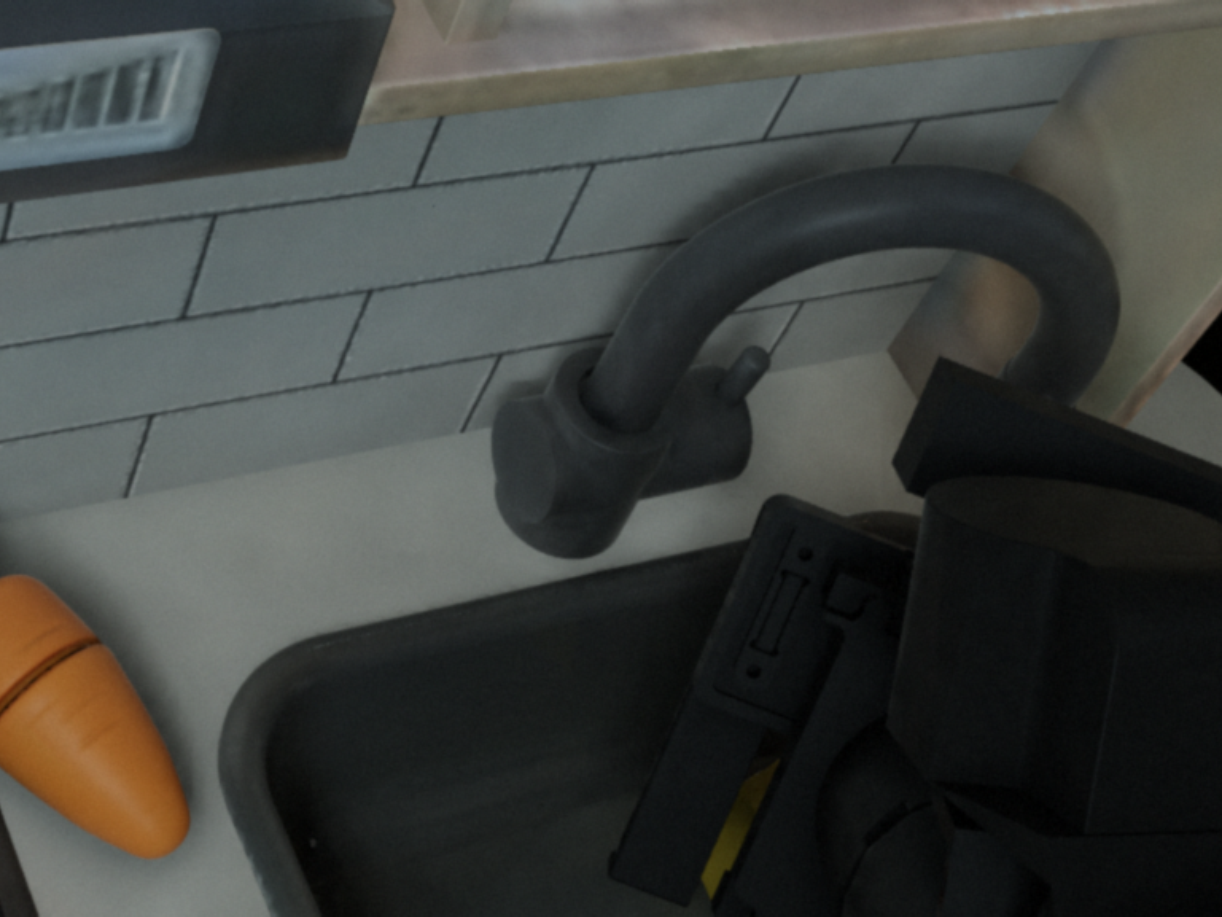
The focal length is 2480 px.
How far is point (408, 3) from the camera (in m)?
0.372
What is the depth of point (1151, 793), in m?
0.423
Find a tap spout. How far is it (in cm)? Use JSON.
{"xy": [1078, 325], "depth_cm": 60.9}
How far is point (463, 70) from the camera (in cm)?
36.7
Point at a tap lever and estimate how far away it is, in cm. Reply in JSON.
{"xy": [729, 414], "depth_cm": 65.1}
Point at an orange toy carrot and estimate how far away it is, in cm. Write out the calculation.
Location: (78, 702)
Endpoints: (29, 684), (184, 839)
Apparent span = √((184 - 29)² + (839 - 684)²) = 219 px
True span ≈ 4.9 cm
Depth = focal length × true span / apparent span = 2480 × 4.9 / 219 = 55.5 cm
